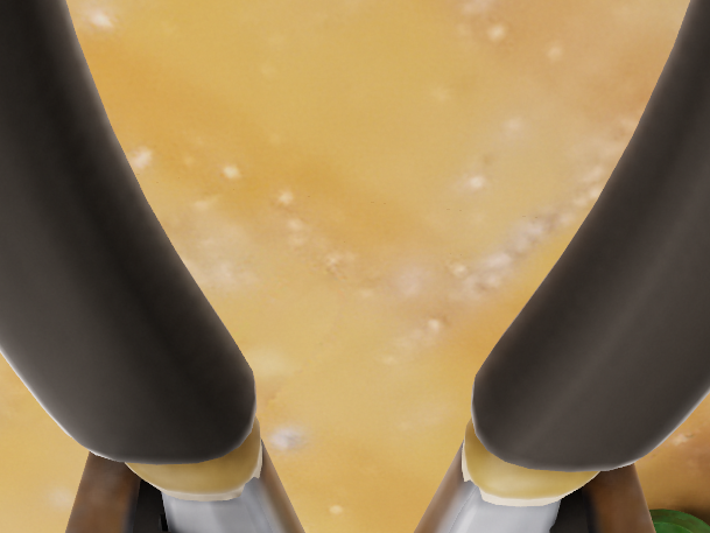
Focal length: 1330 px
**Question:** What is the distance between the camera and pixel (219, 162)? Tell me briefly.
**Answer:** Its depth is about 9.6 inches.

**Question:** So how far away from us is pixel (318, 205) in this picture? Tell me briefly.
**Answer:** It's roughly 9.8 inches from the lens.

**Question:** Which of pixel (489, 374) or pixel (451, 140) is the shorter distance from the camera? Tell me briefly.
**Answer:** I'd say pixel (489, 374).

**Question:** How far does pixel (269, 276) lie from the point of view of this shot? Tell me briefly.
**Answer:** 10.2 inches or so.

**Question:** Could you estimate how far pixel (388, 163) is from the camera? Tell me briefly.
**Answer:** The camera is 9.6 inches from pixel (388, 163).

